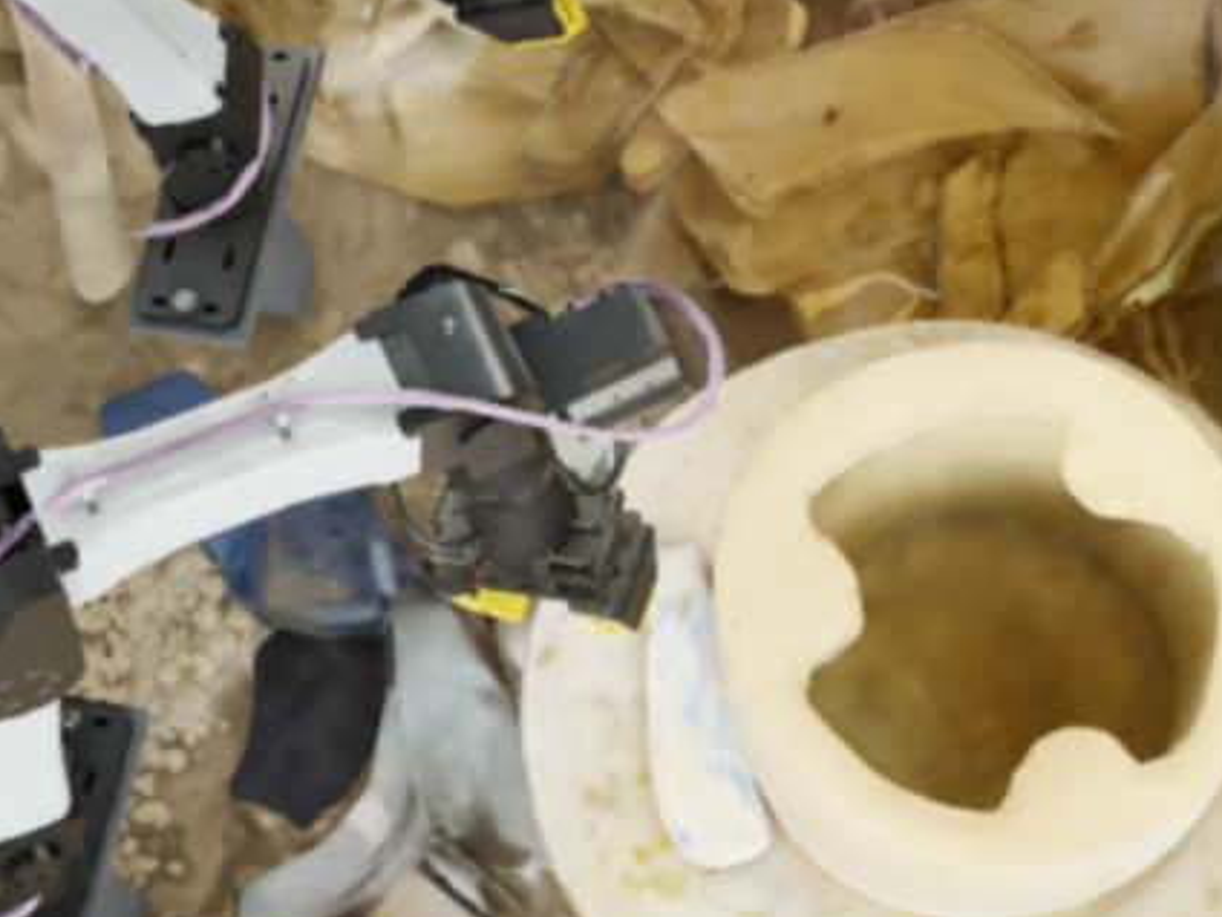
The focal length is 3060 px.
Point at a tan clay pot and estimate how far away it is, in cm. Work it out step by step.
Location: (1056, 618)
Opposite edges: (939, 346), (1051, 910)
Span in pixels = sqrt((1051 - 939)^2 + (910 - 346)^2) = 575 px
Physical span: about 29.4 cm
Distance = focal length * physical span / span in pixels = 3060 * 29.4 / 575 = 156.5 cm
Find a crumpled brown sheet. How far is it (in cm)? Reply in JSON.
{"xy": [1013, 96], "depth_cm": 201.2}
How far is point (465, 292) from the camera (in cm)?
145.9
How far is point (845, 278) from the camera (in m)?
2.042
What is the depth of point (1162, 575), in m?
1.664
